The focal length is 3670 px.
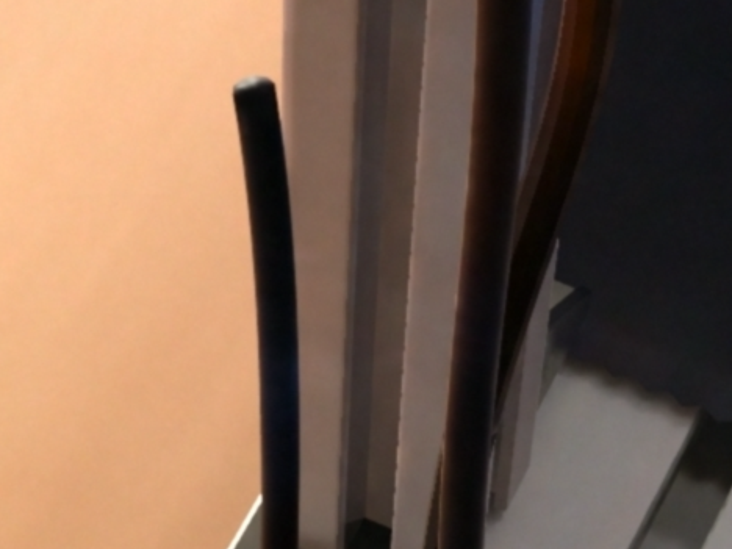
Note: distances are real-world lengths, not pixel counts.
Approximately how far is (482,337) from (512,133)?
4.3 centimetres

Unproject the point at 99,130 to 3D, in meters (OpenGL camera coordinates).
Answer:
(-0.109, 0.059, -1.506)

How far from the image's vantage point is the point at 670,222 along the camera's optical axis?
0.58 meters

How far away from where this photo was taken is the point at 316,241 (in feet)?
1.58

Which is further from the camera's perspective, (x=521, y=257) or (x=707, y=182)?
(x=707, y=182)

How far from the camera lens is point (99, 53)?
1527mm

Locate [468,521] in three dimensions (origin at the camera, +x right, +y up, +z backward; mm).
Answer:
(13, -30, -453)

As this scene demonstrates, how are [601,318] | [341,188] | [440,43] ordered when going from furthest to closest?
[601,318] → [341,188] → [440,43]

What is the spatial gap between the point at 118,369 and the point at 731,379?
0.89m

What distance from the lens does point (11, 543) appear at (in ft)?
4.59

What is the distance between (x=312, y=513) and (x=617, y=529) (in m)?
0.05

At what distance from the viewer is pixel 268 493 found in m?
0.45

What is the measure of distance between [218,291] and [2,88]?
13.4 cm

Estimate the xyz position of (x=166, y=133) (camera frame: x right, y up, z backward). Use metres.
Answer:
(-0.082, 0.058, -1.507)

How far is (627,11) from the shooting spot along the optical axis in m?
0.61

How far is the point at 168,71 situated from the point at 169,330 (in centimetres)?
12.7

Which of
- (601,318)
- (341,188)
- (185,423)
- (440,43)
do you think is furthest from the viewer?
(185,423)

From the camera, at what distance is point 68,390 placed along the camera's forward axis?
143.9 centimetres

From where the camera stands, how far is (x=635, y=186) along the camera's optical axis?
1.930ft

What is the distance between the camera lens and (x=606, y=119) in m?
0.59

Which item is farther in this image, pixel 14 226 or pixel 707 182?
pixel 14 226

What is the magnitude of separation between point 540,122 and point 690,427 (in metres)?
0.13

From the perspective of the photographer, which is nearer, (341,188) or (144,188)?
(341,188)
